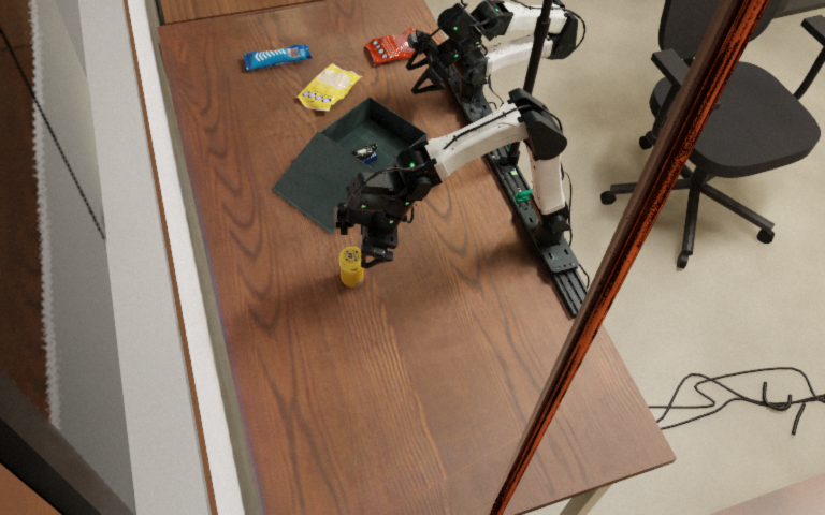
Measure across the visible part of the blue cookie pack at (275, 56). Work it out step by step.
Physical size ≈ 17.9 cm
Edge pixels: (245, 61), (309, 52)
Apparent size = √((309 − 245)² + (61 − 52)²) = 65 px
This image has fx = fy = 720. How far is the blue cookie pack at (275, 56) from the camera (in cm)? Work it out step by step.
Distance from the camera = focal length × physical size / apparent size = 720 × 17.9 / 65 = 198.3 cm
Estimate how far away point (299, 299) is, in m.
1.579
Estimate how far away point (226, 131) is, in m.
1.865
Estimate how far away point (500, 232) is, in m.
1.717
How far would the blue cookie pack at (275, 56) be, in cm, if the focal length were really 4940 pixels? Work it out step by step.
Distance from the camera = focal length × physical size / apparent size = 4940 × 17.9 / 65 = 1360.4 cm
